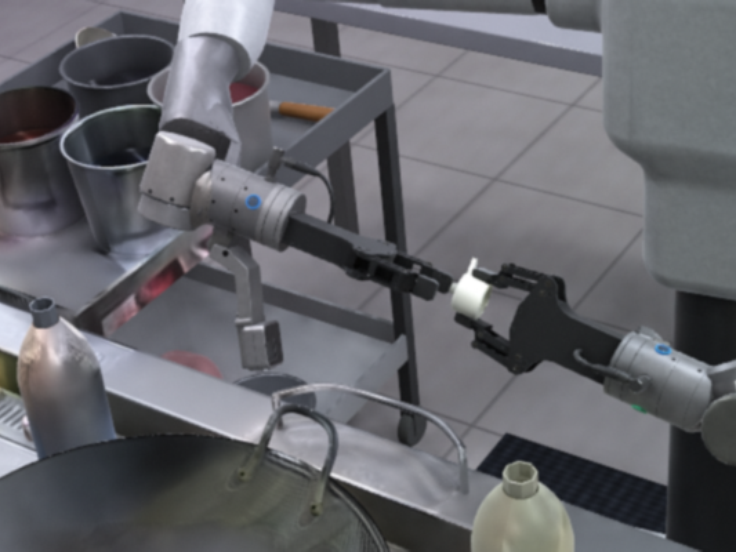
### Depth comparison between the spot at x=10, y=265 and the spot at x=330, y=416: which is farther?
The spot at x=330, y=416.

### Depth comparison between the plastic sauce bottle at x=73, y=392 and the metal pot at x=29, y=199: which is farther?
The metal pot.

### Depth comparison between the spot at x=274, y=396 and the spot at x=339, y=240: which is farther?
The spot at x=274, y=396.

